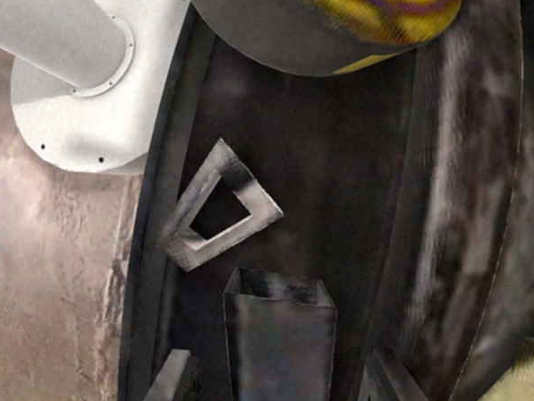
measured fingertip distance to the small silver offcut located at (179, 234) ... 4.8 cm.
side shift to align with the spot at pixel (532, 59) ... Right 7.5 cm.
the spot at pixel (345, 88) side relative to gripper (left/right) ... Right.
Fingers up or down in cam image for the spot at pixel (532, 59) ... Up.
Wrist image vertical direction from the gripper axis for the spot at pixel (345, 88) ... Up.
